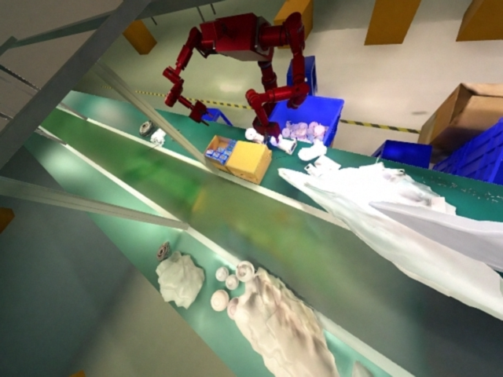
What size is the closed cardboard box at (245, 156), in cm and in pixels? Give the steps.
Physical size ≈ 22.6 cm
Opposite edges: (232, 151), (264, 164)
Size in pixels = sqrt((264 - 232)^2 + (164 - 151)^2) = 35 px
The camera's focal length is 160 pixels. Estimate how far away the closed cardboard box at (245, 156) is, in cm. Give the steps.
Distance from the camera = focal length * physical size / size in pixels = 160 * 22.6 / 35 = 103.3 cm
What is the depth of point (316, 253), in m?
0.823
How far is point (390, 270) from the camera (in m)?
0.710
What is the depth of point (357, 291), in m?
0.718
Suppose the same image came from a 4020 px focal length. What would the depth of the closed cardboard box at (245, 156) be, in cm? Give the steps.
Distance from the camera = focal length * physical size / size in pixels = 4020 * 22.6 / 35 = 2595.8 cm
